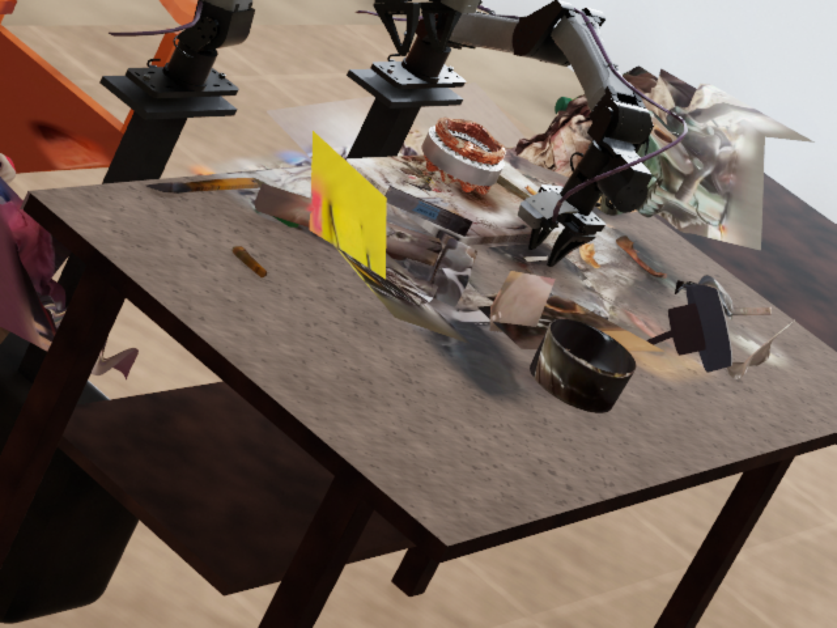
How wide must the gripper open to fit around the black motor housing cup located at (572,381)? about 0.13 m
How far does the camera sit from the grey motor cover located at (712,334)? about 4.31 m
